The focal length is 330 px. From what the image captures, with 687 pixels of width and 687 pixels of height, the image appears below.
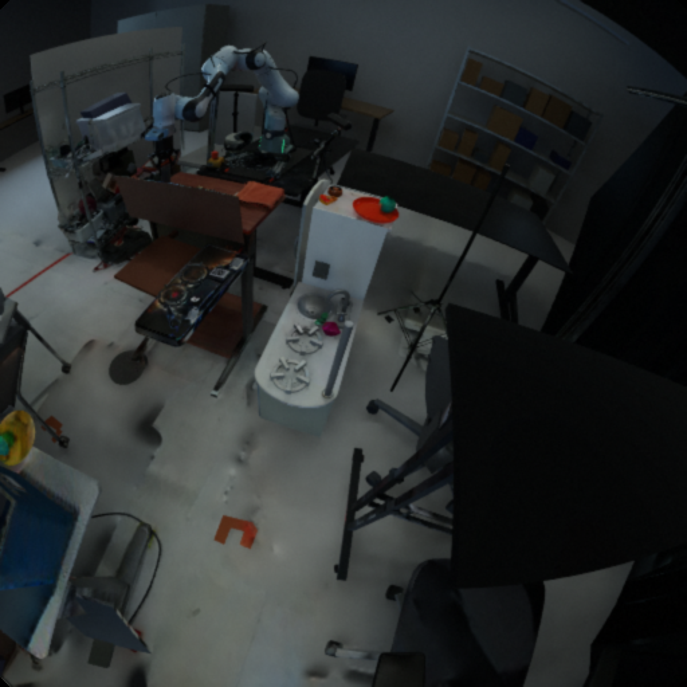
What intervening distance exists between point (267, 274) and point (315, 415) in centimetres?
109.9

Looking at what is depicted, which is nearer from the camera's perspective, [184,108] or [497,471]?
[497,471]

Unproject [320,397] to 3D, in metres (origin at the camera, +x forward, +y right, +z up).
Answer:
(1.104, -0.079, -0.184)

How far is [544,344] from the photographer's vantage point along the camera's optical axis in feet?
2.022

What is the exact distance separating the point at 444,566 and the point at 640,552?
573 millimetres

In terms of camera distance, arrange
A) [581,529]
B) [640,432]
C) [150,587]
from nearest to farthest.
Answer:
[581,529]
[640,432]
[150,587]

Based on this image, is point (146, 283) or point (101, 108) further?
point (101, 108)

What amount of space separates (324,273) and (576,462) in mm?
1155

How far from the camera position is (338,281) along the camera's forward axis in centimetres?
139.0

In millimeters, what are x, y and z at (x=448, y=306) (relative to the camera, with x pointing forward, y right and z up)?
(622, 206, 72)

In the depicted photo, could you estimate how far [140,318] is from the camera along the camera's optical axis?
91.7 centimetres

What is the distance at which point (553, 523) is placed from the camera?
14.76 inches

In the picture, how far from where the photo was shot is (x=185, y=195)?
1007 mm

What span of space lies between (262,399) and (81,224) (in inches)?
75.39

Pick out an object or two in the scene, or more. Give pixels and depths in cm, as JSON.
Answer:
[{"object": "orange towel", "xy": [248, 195], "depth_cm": 124.4}, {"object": "red plate", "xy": [361, 207], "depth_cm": 121.3}]

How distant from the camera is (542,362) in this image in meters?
0.580

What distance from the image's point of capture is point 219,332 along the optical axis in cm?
166.4

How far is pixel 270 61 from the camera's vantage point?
1109mm
